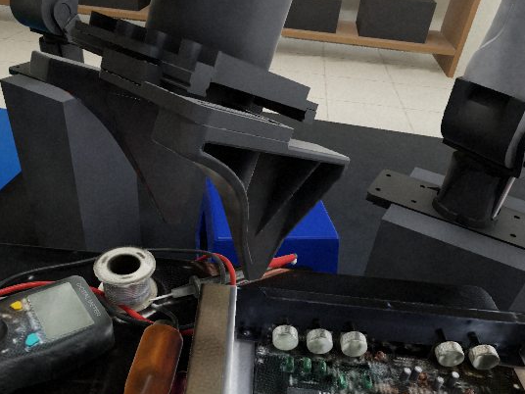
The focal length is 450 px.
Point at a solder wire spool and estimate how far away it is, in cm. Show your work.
Position in the image: (115, 269)
Opposite edges: (123, 246), (127, 306)
Size in the image = sqrt((127 - 123)^2 + (306 - 246)^2) = 60 px
Physical size ≈ 4.7 cm
Depth = focal length * physical size / size in the image = 450 * 4.7 / 60 = 35.2 cm
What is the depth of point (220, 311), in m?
0.277
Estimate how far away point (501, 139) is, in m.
0.386
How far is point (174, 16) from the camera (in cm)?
17.4
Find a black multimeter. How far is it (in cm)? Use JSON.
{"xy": [8, 363], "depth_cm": 26.7}
